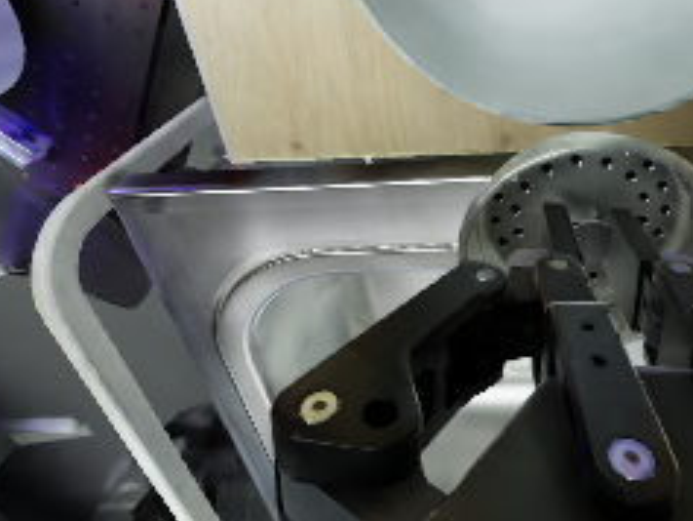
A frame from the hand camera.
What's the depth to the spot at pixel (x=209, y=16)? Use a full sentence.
From where the picture was taken, the spot at pixel (x=209, y=16) is about 263 mm away.
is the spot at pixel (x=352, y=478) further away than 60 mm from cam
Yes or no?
Yes
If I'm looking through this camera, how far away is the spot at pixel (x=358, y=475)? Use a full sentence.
The spot at pixel (x=358, y=475) has a depth from the camera of 83 mm.
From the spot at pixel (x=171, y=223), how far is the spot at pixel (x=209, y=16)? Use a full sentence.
The spot at pixel (x=171, y=223) and the spot at pixel (x=209, y=16) are 150 mm apart.
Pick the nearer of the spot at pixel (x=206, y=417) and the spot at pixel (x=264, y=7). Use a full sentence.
Of the spot at pixel (x=206, y=417) and the spot at pixel (x=264, y=7), the lower depth value goes to the spot at pixel (x=264, y=7).
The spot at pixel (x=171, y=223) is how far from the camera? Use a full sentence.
The camera is separated from the spot at pixel (x=171, y=223) by 371 mm.
